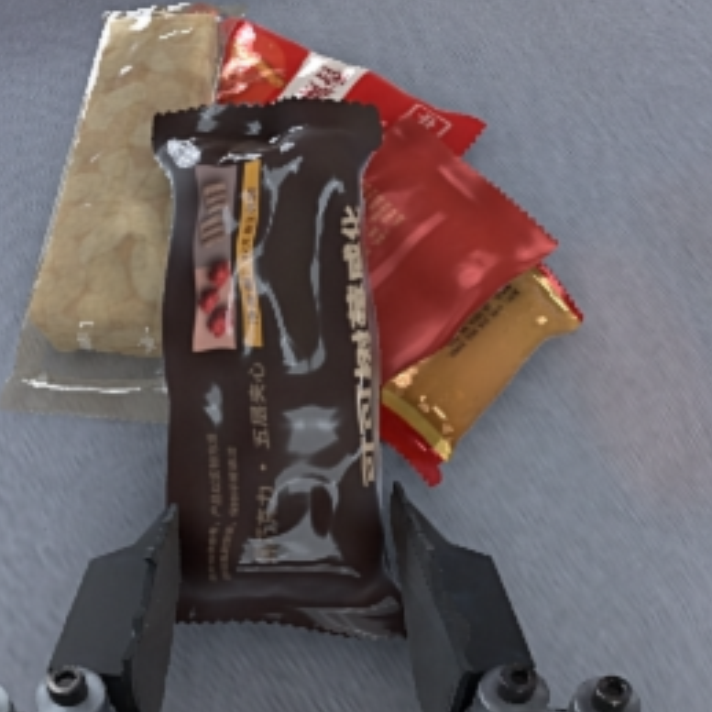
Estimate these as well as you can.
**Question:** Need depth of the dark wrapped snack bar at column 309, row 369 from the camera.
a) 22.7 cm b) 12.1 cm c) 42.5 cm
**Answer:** b) 12.1 cm

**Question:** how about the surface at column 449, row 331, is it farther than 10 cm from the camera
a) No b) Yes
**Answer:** b) Yes

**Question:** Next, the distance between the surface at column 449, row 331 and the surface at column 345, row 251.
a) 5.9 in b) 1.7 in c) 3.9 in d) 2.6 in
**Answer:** b) 1.7 in

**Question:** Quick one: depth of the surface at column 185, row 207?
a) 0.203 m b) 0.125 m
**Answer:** b) 0.125 m

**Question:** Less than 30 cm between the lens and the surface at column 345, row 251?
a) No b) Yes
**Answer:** b) Yes

